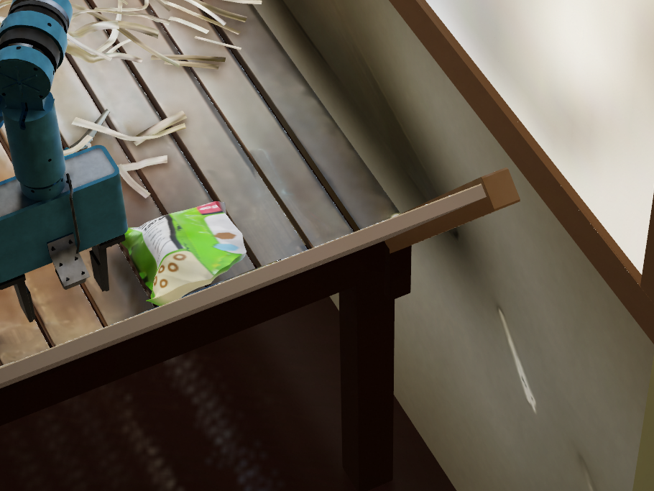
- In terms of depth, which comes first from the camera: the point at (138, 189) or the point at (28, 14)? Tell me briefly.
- Pretty sure it's the point at (28, 14).
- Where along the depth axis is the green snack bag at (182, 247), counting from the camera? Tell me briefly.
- About 7.5 feet from the camera.
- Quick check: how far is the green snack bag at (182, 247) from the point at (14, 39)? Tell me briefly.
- approx 1.5 feet
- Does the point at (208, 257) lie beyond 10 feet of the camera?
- no
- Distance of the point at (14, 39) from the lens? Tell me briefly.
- It's 6.3 feet away.
